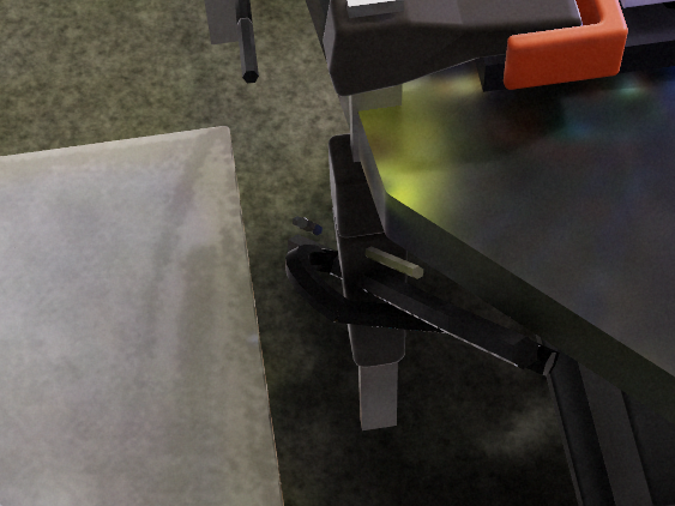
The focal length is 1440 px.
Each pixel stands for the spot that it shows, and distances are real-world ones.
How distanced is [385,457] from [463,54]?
815mm

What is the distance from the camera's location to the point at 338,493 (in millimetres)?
1196

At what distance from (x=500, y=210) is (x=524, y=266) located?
0.021 metres

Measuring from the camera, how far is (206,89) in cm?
142.7

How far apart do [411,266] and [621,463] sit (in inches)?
19.35

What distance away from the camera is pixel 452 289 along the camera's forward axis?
1.298 meters

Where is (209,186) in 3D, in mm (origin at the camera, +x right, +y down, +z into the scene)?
(-73, -38, 823)

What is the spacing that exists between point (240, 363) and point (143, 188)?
12.8cm

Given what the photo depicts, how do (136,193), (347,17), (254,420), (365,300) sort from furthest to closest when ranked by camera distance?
(136,193)
(254,420)
(365,300)
(347,17)

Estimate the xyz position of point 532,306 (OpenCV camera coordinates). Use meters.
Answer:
(0.058, 0.016, 0.428)

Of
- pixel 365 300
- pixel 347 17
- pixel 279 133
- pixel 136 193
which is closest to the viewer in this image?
pixel 347 17

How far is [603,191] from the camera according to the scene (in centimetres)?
43.6

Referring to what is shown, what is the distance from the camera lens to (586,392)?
99.3 cm

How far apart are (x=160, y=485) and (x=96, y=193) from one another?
0.185 m

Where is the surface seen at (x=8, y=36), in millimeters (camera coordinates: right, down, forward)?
(-332, -219, 1470)

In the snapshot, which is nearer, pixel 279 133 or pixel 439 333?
pixel 439 333

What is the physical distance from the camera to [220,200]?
817 millimetres

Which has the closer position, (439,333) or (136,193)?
(136,193)

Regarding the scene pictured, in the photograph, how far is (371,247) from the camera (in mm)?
505

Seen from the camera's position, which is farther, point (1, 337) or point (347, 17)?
point (1, 337)

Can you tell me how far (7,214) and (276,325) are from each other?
0.492 m

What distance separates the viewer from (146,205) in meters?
0.817

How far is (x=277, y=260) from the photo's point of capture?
51.93 inches
